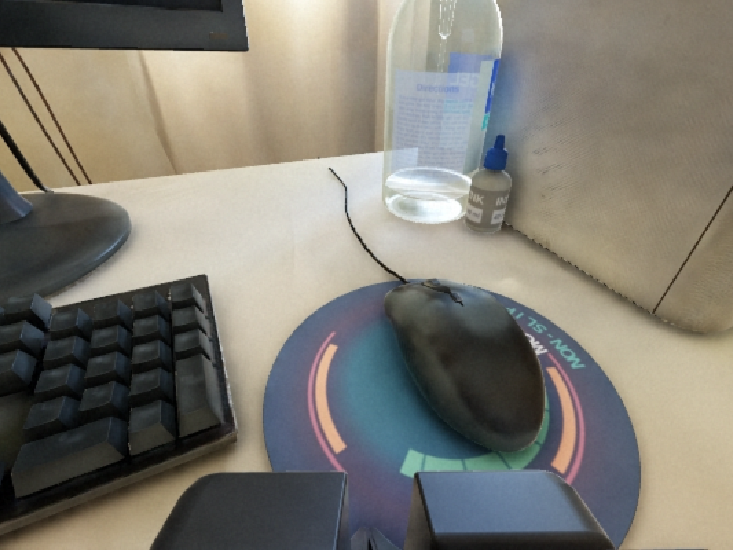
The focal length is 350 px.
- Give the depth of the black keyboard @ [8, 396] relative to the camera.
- approximately 6.9 in
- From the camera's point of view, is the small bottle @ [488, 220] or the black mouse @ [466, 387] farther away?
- the small bottle
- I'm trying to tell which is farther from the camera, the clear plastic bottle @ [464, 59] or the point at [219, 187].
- the point at [219, 187]
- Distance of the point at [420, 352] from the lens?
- approximately 7.1 in
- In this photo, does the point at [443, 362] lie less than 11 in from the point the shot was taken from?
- yep
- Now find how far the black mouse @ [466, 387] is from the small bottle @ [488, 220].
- approximately 8.3 in
